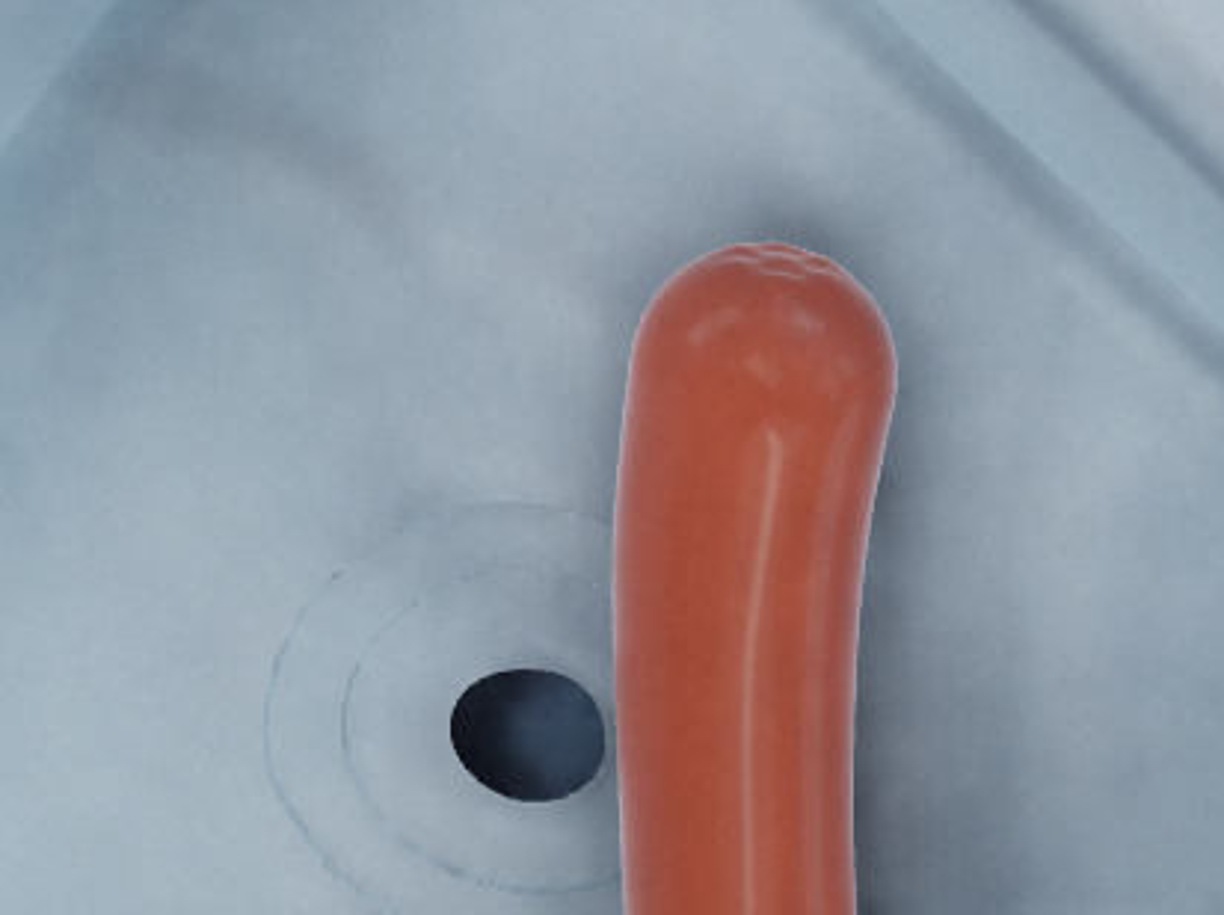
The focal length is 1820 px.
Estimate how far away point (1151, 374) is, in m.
0.20
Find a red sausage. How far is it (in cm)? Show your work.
Position in the image: (783, 540)
Opposite edges: (614, 571), (862, 591)
Size in the image = √((862 − 614)² + (591 − 571)²) = 249 px
Real size ≈ 2.5 cm
Distance = focal length × real size ÷ size in the image = 1820 × 2.5 ÷ 249 = 18.3 cm
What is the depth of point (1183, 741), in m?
0.21
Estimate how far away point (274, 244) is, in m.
0.20
